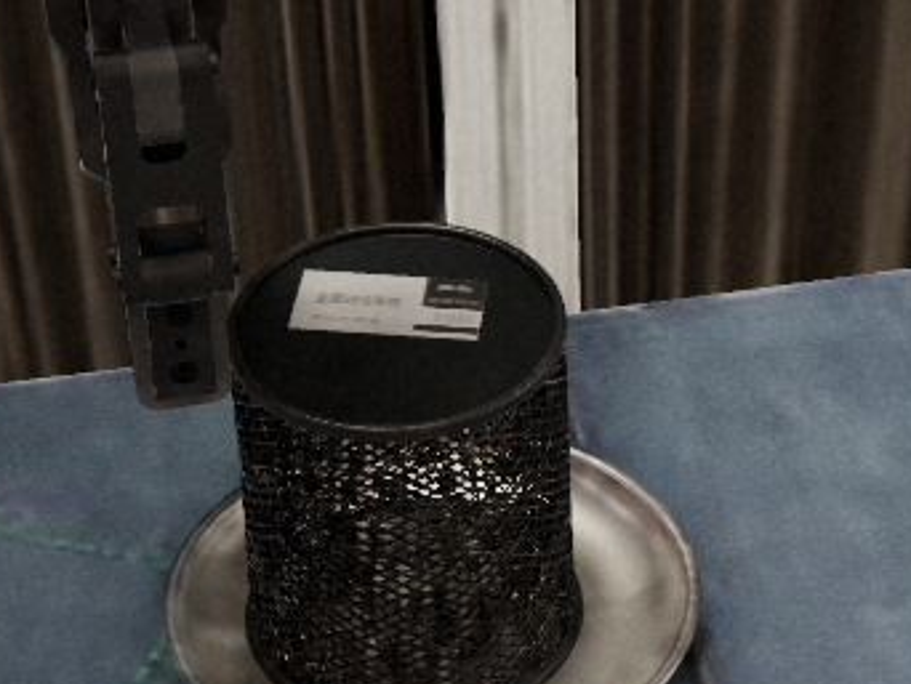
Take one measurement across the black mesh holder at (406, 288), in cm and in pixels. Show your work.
True size ≈ 8.2 cm
Edges: (239, 485), (569, 466)
Apparent size = √((569 − 239)² + (485 − 466)²) = 331 px
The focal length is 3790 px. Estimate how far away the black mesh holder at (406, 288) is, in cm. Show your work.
Depth = focal length × true size ÷ apparent size = 3790 × 8.2 ÷ 331 = 93.9 cm
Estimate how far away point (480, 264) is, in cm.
93.9
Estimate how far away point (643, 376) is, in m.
1.06
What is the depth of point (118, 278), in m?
0.82
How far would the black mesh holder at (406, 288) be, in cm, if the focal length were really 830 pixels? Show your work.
Depth = focal length × true size ÷ apparent size = 830 × 8.2 ÷ 331 = 20.6 cm
